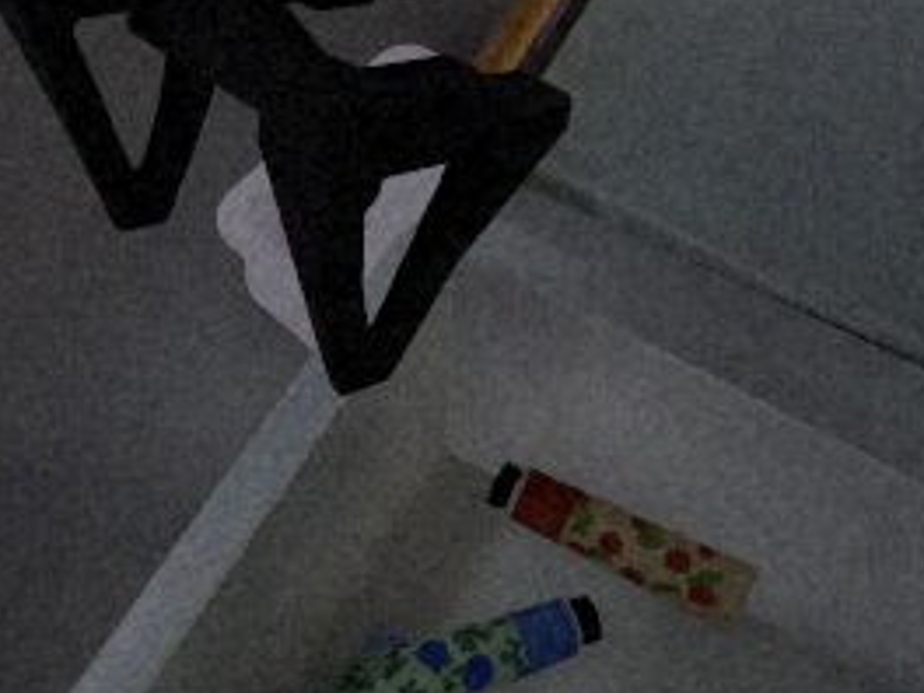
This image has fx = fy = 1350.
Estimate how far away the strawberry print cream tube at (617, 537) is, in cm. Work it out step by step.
True size ≈ 10.9 cm
Edge pixels: (515, 486), (745, 601)
Apparent size = sqrt((745 - 515)^2 + (601 - 486)^2) = 257 px
Distance = focal length * true size / apparent size = 1350 * 10.9 / 257 = 57.3 cm
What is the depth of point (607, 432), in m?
0.553
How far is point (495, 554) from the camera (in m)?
0.582
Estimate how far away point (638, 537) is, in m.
0.570
